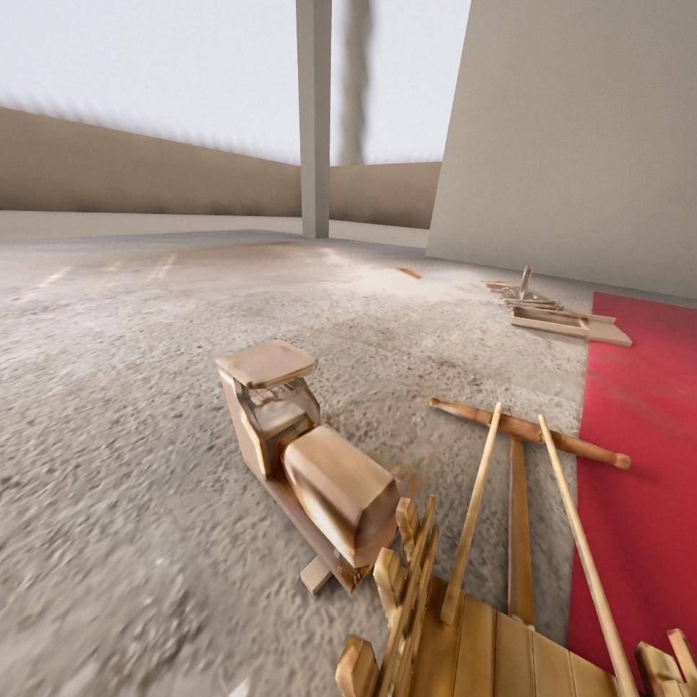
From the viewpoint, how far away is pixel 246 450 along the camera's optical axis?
1.276 feet

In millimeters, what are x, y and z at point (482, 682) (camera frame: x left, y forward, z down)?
(-107, 206, 274)

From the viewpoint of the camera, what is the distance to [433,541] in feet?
0.89

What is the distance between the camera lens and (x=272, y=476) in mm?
370

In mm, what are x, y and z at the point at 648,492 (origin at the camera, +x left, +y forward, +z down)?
(-468, 407, 230)

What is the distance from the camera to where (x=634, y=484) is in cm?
41.9

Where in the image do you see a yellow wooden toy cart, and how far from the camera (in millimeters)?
(479,675), 209 millimeters

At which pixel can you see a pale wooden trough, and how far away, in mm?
(592, 330), 992 mm

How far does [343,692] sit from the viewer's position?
0.15 meters

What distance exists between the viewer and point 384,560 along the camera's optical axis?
0.20 meters

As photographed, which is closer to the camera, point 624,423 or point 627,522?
point 627,522

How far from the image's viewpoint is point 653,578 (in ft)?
1.00

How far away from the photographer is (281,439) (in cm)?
43.3

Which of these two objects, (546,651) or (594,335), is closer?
(546,651)

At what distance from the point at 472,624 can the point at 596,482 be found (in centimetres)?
33.5

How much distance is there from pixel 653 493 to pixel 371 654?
522mm

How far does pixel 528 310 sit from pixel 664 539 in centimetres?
99.6

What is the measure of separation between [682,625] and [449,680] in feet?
0.91

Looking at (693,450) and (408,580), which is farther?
(693,450)
